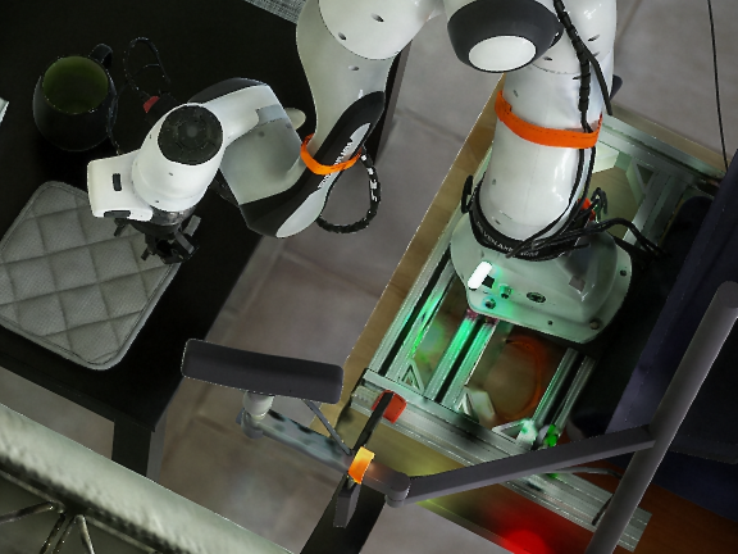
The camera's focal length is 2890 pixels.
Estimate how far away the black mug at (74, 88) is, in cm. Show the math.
Actual size ≈ 12.1 cm
Endpoints: (74, 53), (74, 151)
Size in the image = 151 − 53 = 98 px
Depth = focal length × actual size ÷ size in the image = 2890 × 12.1 ÷ 98 = 356.8 cm
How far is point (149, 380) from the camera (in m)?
3.513
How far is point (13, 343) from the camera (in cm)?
352.2
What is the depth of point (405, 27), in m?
2.993
